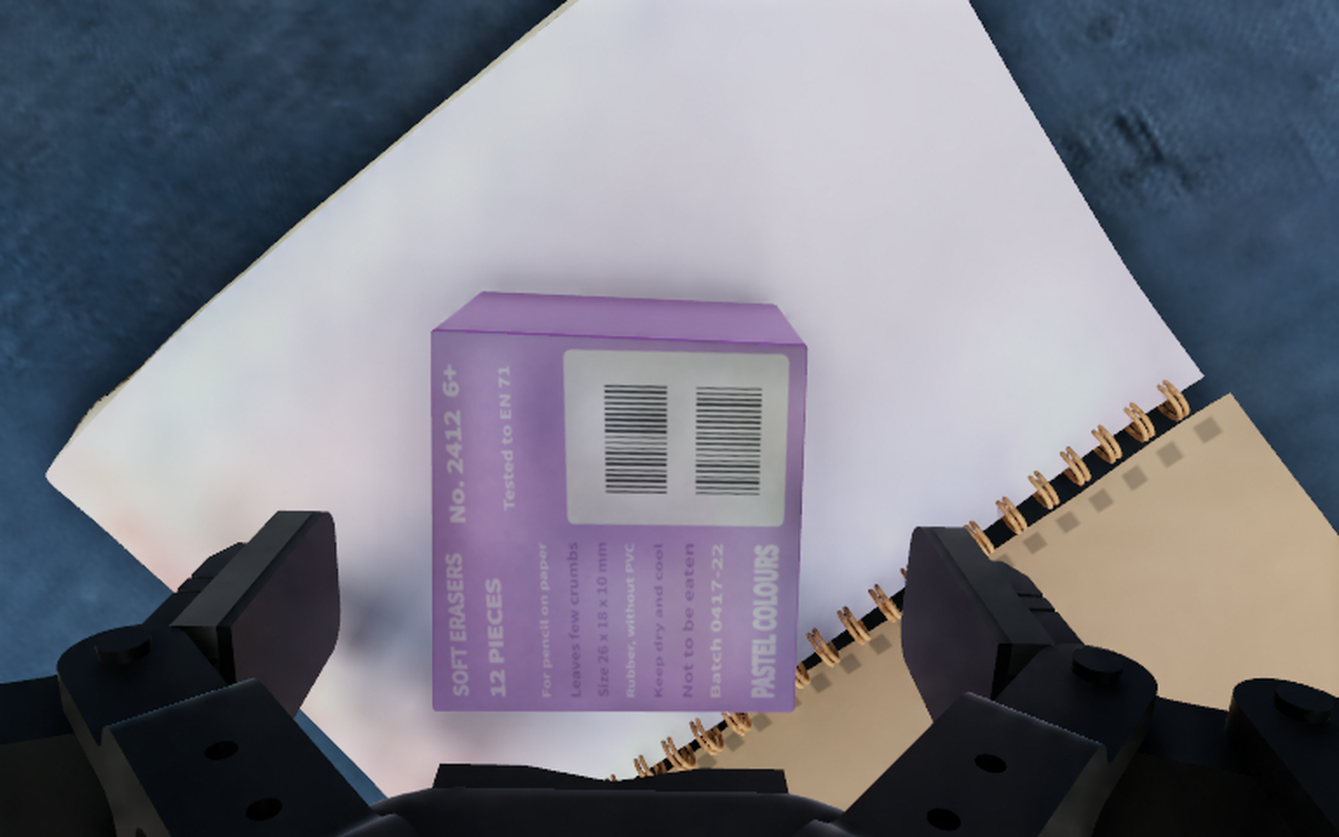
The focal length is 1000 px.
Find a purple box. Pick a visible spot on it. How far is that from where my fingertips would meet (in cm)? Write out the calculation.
Where the fingertips would meet: at (625, 560), depth ≈ 15.5 cm
Purple box: at (591, 475), depth ≈ 16.3 cm
Ahead = object depth - fingertip depth = 16.3 - 15.5 = 0.8 cm
Right of the fingertips ≈ -0.6 cm
Down from the fingertips ≈ -1.3 cm
Distance = sqrt(ahead^2 + right^2 + down^2) = sqrt(0.8^2 + (-0.6)^2 + (-1.3)^2) = 1.6 cm
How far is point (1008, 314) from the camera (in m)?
0.21
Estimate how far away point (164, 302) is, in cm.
21.4
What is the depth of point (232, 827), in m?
0.07
